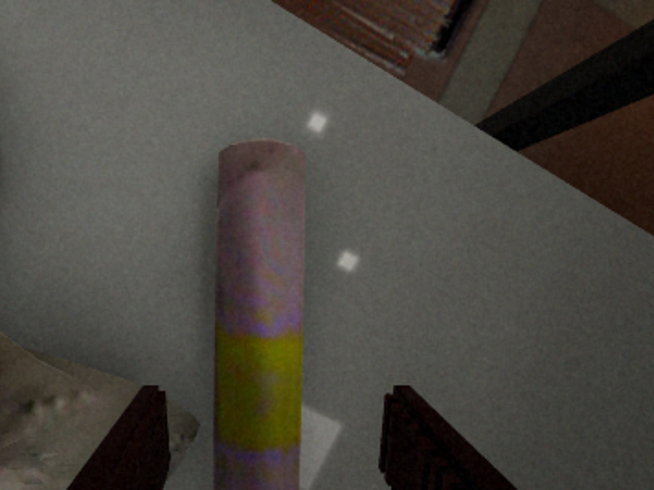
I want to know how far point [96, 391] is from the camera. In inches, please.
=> 4.0 inches
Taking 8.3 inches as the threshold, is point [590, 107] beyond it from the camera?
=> yes
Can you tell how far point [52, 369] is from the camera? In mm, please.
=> 96 millimetres
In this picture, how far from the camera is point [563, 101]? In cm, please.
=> 41.3 centimetres
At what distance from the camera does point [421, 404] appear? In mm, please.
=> 80 millimetres
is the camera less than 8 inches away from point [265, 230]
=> yes
